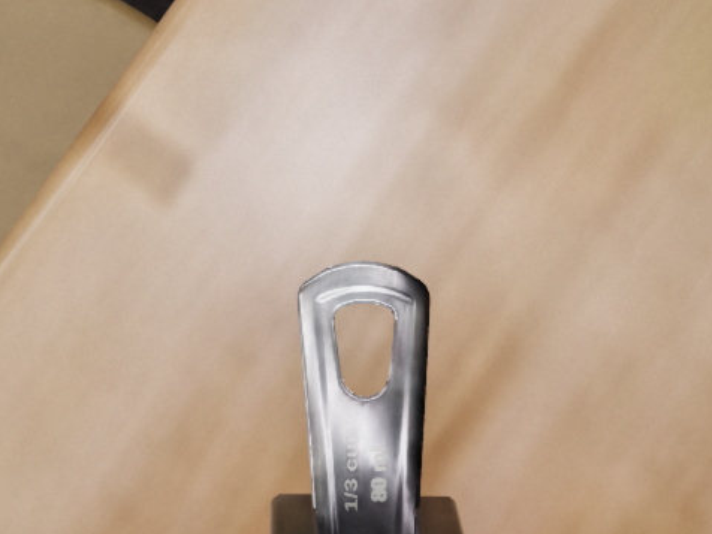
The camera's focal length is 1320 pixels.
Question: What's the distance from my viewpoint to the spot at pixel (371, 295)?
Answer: Approx. 203mm.

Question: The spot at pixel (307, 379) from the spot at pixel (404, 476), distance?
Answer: Approx. 20mm.

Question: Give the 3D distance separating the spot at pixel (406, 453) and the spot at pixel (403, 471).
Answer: Approx. 3mm.

